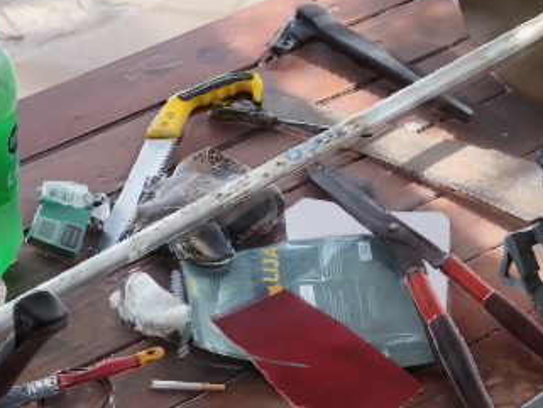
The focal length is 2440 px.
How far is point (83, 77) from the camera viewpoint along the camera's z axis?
10.095 feet

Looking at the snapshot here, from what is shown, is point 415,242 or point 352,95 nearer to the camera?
point 415,242

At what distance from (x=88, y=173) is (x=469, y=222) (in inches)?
18.09

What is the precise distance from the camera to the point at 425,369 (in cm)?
269.6

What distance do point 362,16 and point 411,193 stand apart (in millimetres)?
368

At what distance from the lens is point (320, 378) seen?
2.667 metres

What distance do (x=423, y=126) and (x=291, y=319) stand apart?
42.0 centimetres

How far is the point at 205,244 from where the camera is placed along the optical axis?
109.24 inches

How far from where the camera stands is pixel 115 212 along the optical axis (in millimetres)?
2860

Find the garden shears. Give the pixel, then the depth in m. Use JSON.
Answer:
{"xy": [394, 234], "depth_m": 2.806}

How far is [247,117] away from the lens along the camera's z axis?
2.999m

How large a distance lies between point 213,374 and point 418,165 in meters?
0.436

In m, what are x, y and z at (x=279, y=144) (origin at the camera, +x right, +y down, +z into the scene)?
(0.010, -0.073, 2.992)

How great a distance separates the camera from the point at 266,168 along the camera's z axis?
2752 mm

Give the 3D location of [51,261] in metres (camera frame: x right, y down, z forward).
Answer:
(-0.252, 0.066, 2.804)

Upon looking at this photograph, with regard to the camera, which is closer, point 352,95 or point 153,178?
point 153,178

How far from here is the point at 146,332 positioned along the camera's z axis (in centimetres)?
270.6
